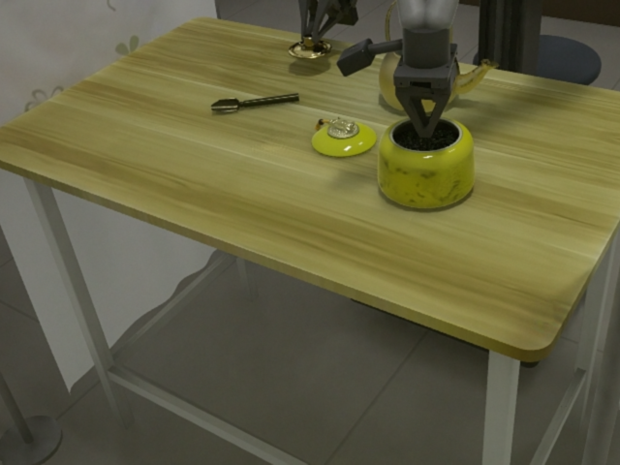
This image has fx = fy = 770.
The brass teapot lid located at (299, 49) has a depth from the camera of 4.4 feet.
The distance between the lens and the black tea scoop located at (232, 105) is 4.2 feet.
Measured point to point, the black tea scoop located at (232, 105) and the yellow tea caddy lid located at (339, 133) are 0.8 feet apart.
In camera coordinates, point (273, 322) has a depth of 6.4 feet.
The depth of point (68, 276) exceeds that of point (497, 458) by 1.4 feet.
